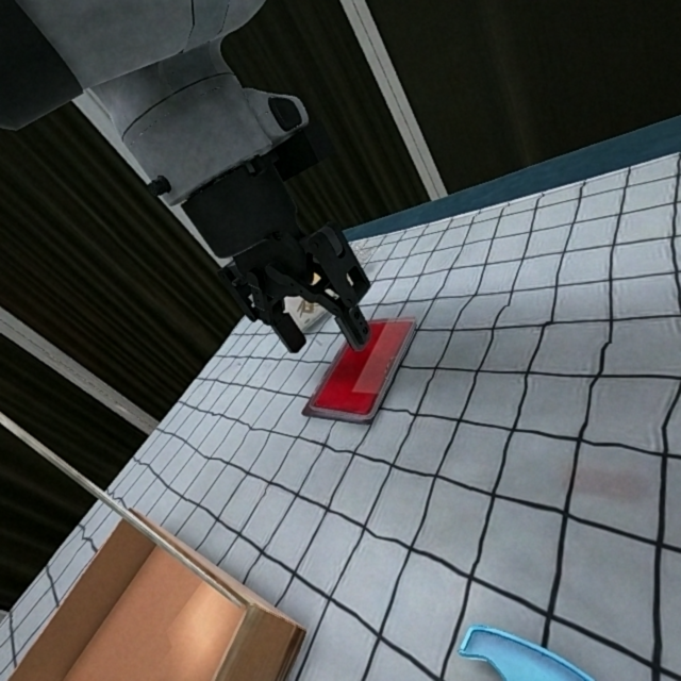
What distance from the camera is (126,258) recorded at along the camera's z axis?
74.4 cm

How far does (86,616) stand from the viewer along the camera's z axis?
307 mm

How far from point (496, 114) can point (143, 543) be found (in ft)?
3.086

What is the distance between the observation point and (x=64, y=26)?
125 mm

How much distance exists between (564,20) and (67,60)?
85.6 cm

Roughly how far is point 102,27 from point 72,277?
79.2 centimetres

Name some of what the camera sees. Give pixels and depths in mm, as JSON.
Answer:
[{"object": "red flat case", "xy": [343, 399], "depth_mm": 341}]

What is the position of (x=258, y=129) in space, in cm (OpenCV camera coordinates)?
(-5.5, -14.2, 24.4)

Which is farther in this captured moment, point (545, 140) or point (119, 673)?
point (545, 140)

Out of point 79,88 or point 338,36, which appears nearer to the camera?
point 79,88

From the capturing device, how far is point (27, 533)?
2.077 feet

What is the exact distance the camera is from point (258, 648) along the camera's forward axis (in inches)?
7.82

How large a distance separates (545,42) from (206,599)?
973 millimetres

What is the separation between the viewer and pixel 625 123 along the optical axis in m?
0.739

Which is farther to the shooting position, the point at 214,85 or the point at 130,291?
the point at 130,291

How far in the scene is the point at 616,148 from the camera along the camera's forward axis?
413mm

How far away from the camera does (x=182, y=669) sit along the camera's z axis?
0.246 meters

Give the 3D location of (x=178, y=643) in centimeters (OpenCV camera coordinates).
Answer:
(-11.6, 21.7, 26.2)
